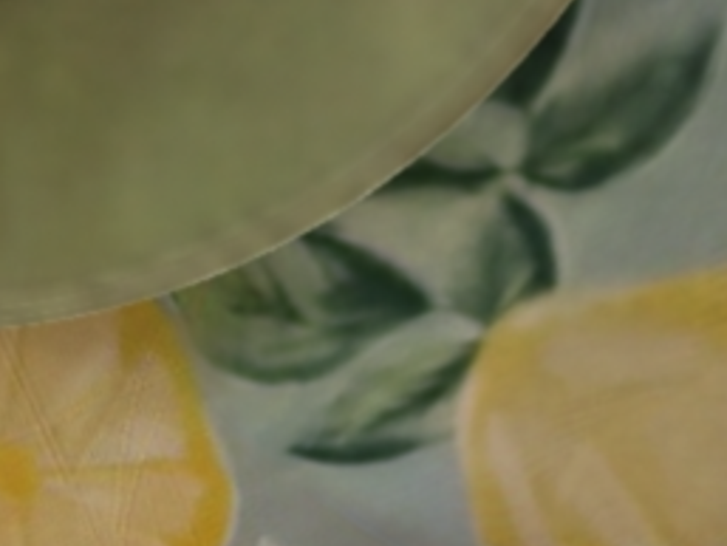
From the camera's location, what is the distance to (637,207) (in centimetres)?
20.6

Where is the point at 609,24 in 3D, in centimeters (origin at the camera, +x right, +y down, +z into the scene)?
(3.2, -3.3, 19.5)

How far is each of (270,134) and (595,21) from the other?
6.8 centimetres

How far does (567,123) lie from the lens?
20.0cm

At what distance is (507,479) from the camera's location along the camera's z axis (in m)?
0.221

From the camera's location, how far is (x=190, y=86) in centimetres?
15.7

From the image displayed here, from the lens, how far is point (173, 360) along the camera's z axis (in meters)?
0.209

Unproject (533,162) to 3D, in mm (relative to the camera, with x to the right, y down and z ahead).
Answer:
(23, -15, 202)

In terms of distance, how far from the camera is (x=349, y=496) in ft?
0.725

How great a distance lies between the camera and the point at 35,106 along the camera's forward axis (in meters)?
0.161

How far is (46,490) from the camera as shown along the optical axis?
0.710 ft

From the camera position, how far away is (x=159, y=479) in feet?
0.711

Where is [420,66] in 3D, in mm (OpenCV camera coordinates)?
(5, -19, 135)

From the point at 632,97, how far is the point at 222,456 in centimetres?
7.9
